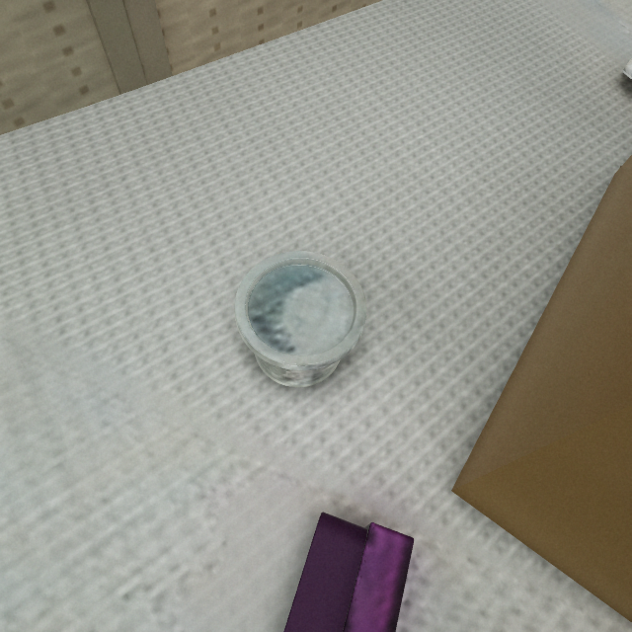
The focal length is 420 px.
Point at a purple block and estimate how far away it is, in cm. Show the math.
Location: (337, 569)
Opposite edges: (302, 571), (403, 593)
Apparent span = sqrt((403 - 302)**2 + (593 - 571)**2) = 103 px
True span ~ 3.6 cm
Depth = focal length * true span / apparent span = 420 * 3.6 / 103 = 14.7 cm
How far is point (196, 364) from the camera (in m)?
0.21
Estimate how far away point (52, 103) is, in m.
0.37
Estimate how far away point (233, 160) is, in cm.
28.1
